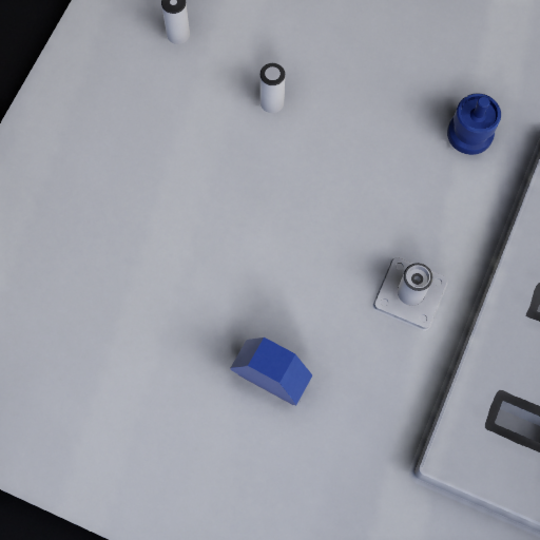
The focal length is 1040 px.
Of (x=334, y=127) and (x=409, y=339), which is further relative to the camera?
(x=334, y=127)

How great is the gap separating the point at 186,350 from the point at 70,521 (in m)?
0.058

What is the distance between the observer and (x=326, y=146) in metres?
0.327

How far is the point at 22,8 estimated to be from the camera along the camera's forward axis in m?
0.351

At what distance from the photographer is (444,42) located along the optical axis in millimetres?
339

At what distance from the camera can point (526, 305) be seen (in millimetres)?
302

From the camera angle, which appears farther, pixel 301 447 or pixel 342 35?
pixel 342 35

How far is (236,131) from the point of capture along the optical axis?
32.9cm

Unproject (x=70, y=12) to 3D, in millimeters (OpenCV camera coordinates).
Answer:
(-66, -85, 342)

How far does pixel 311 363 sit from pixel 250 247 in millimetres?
41

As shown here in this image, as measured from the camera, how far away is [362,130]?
32.9cm

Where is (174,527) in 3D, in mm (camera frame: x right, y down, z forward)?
(-27, 72, 290)

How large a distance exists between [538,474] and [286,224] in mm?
104

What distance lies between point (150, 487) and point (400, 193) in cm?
11.7

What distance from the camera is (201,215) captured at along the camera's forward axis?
1.048ft

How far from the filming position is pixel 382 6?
1.126 feet
